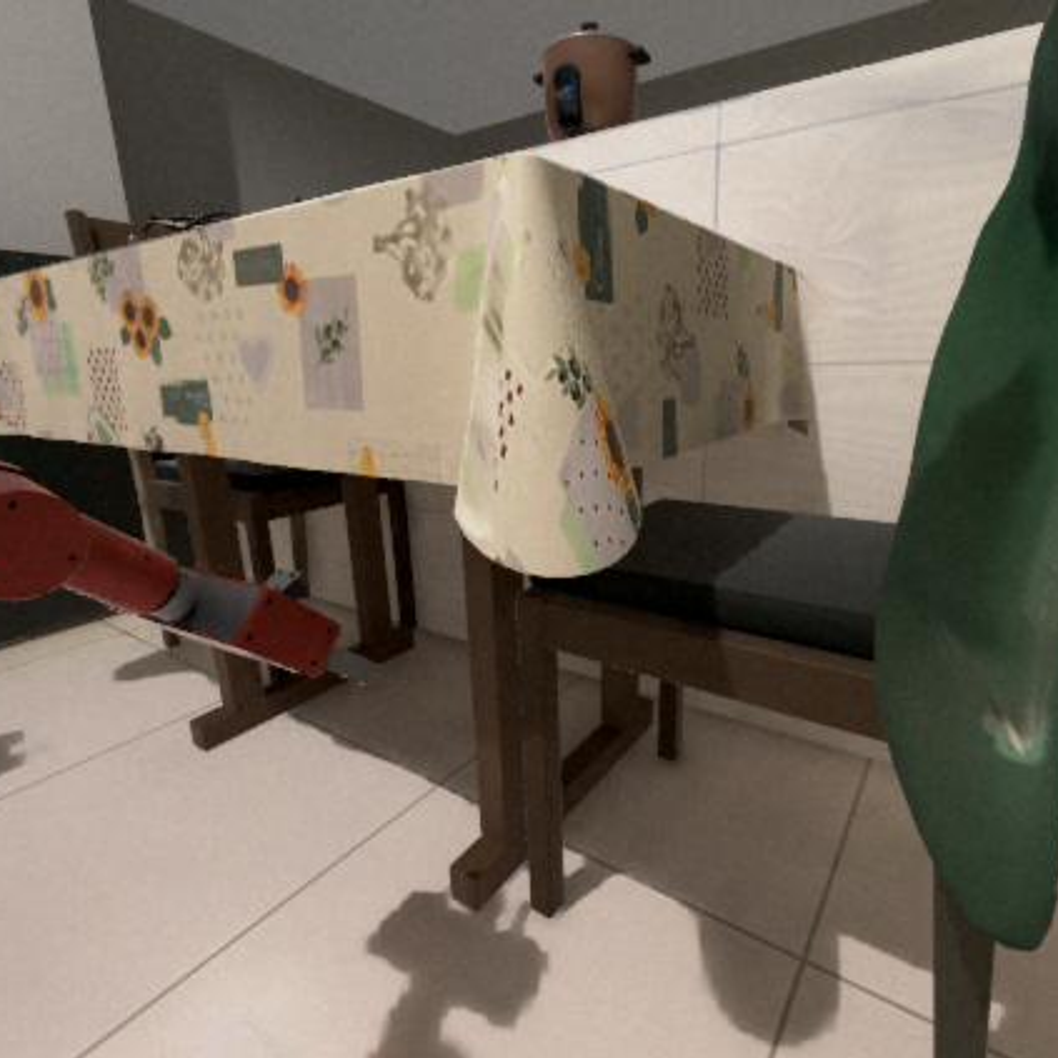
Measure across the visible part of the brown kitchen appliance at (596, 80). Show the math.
Physical span ≈ 16.6 cm
Edge pixels: (543, 94), (637, 70)
Apparent span = √((637 - 543)² + (94 - 70)²) = 97 px
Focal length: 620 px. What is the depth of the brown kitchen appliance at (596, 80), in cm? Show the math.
Depth = focal length · physical span / apparent span = 620 · 16.6 / 97 = 106.1 cm
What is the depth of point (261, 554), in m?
1.203
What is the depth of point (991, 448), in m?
0.343
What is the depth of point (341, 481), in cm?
134.5
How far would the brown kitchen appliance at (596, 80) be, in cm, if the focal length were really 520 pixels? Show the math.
Depth = focal length · physical span / apparent span = 520 · 16.6 / 97 = 89.0 cm
